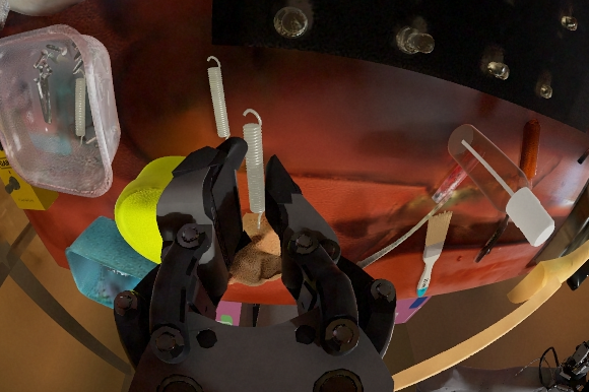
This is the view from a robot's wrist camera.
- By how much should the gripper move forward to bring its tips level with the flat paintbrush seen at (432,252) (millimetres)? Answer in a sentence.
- Along the tool axis, the flat paintbrush seen at (432,252) sits beyond the tool tip by 11 millimetres.
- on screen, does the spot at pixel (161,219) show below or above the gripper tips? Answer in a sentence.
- In the photo, the spot at pixel (161,219) is below the gripper tips.
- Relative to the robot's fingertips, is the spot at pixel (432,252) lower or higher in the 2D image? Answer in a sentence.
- In the 2D image, the spot at pixel (432,252) appears lower than the robot's fingertips.
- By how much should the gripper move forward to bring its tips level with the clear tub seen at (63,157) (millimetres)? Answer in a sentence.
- Along the tool axis, the clear tub seen at (63,157) sits beyond the tool tip by 50 millimetres.
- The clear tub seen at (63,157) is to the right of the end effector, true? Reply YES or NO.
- NO
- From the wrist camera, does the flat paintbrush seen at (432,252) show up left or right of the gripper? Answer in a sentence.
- For alignment with the flat paintbrush seen at (432,252), the direction of travel is right.
